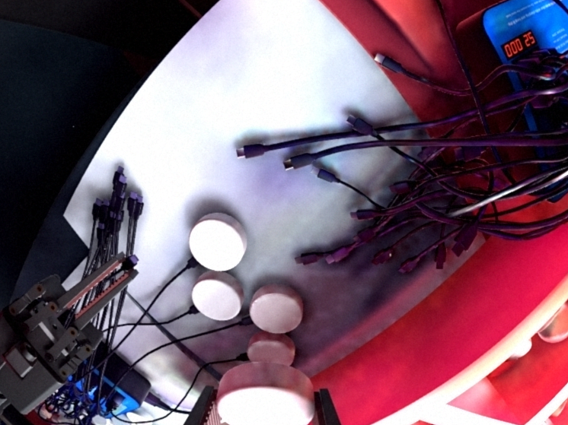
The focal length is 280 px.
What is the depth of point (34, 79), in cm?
90.4
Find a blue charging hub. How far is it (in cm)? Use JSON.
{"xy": [558, 71], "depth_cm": 9.4}
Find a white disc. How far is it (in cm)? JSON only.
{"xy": [277, 313], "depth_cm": 24.6}
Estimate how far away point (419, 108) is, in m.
0.195
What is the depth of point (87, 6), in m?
0.279
